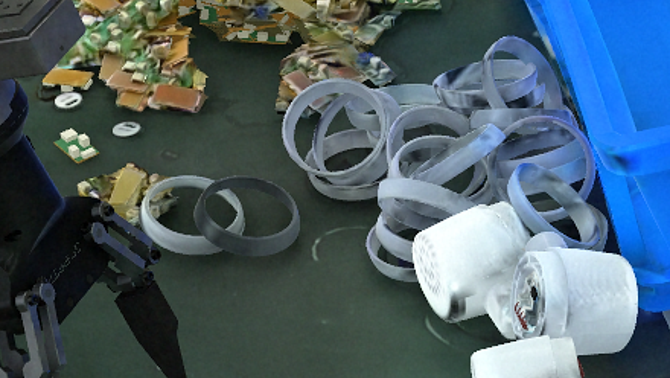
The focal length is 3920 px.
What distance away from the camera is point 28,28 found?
1.825 meters

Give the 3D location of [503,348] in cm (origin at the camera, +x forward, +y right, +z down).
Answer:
(210.8, 9.0, 8.6)

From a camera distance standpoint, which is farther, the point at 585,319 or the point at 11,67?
the point at 585,319

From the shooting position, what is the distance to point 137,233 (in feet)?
6.455

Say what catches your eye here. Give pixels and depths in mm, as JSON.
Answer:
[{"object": "grey ring", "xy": [244, 244], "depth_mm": 2282}, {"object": "white housing", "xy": [475, 264], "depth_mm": 2190}]

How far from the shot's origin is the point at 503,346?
6.924 ft

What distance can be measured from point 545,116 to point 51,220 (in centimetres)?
44.9

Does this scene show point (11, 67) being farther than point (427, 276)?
No

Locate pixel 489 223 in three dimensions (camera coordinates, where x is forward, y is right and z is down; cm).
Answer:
(220.0, 8.7, 1.9)

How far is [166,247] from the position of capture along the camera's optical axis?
7.529ft

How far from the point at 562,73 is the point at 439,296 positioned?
241mm

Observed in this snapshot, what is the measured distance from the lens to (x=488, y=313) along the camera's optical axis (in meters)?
2.200

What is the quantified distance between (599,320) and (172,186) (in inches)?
12.54

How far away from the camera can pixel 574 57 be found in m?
2.197

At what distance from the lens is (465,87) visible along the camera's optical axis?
93.89 inches

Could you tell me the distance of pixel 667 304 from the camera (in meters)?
2.194

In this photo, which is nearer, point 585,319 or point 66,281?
point 66,281

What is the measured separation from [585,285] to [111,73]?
44.3cm
